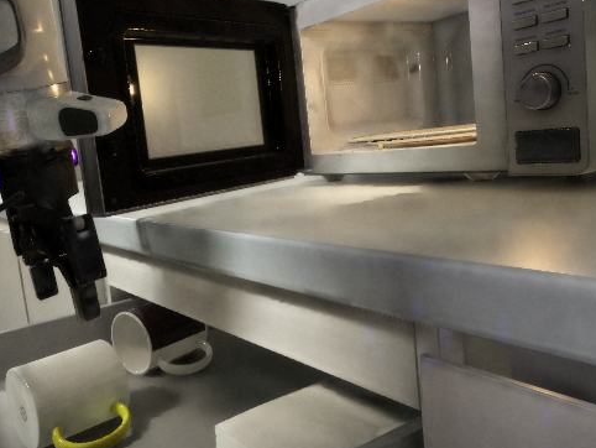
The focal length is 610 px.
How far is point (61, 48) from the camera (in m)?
1.880
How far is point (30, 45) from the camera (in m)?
0.488
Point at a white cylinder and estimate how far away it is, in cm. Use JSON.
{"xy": [58, 394], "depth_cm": 57.1}
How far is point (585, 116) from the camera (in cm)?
50.5
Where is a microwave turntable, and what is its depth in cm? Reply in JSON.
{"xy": [438, 134], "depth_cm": 69.1}
